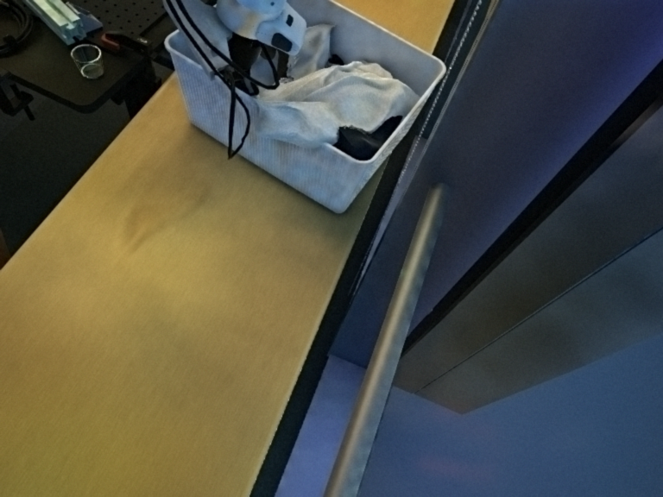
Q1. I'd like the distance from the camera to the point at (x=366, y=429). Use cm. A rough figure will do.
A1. 46 centimeters

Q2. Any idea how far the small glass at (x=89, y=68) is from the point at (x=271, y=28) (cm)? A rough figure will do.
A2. 39 centimeters

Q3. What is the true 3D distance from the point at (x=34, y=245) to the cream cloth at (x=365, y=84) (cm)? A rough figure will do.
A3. 56 centimeters

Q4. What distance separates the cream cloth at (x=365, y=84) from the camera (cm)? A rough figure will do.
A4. 70 centimeters

